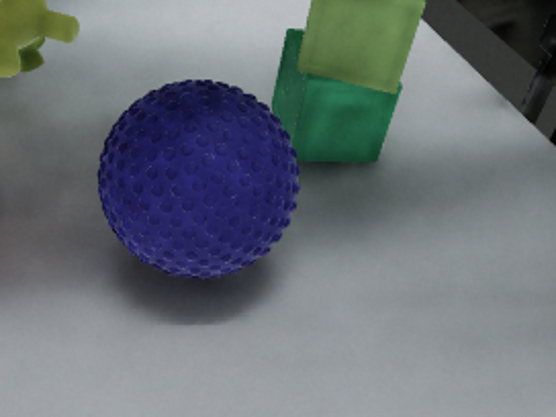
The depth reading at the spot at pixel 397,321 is 340 mm.
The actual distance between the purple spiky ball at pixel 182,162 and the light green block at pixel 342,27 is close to 130 mm.
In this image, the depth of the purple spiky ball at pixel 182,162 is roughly 282 mm.
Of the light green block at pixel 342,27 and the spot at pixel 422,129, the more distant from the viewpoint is the spot at pixel 422,129.
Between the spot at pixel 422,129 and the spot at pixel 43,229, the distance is 239 mm.
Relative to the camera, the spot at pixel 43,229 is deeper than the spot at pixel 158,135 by 60 mm.
